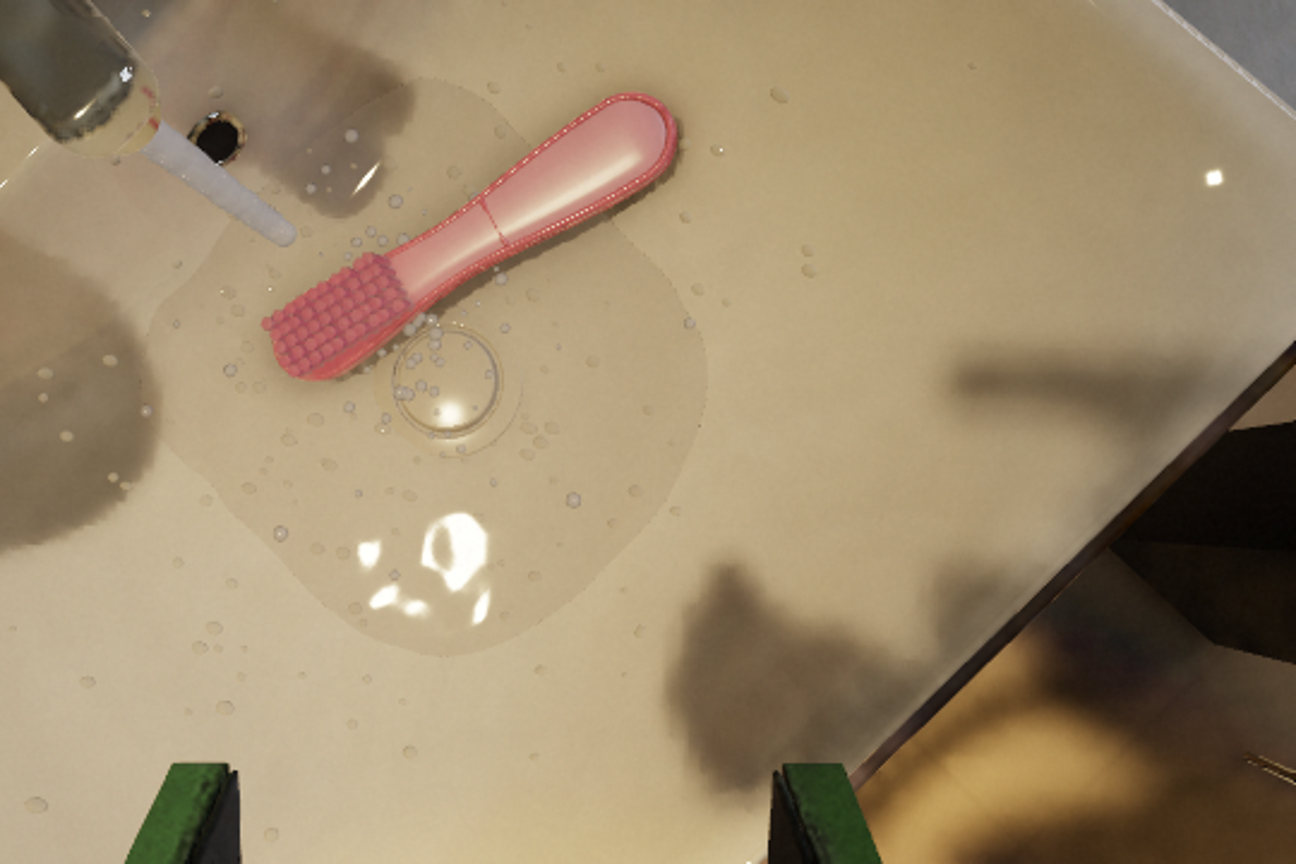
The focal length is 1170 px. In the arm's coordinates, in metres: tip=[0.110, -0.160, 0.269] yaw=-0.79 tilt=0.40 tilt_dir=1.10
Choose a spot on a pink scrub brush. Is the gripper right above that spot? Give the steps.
Pink scrub brush: at (438, 260)
Going straight down, the gripper lands at: (616, 620)
Gap right in the image ≈ -0.065 m
Gap up in the image ≈ 0.132 m
Image right, in the arm's axes = (cos(yaw), sin(yaw)) = (cos(-0.79), sin(-0.79)) = (0.704, -0.710)
Image up, in the arm's axes = (-sin(yaw), cos(yaw)) = (0.710, 0.704)
Move = gap right × image right + gap up × image up = -0.065 × (0.704, -0.710) + 0.132 × (0.710, 0.704) = (0.048, 0.139) m
New position = tip + move = (0.110, -0.160) + (0.048, 0.139) = (0.158, -0.021) m
Length of the move = √(0.048² + 0.139²) = 0.147 m
Lined up (within 0.02 m)? 0.147 ≥ 0.02, so no
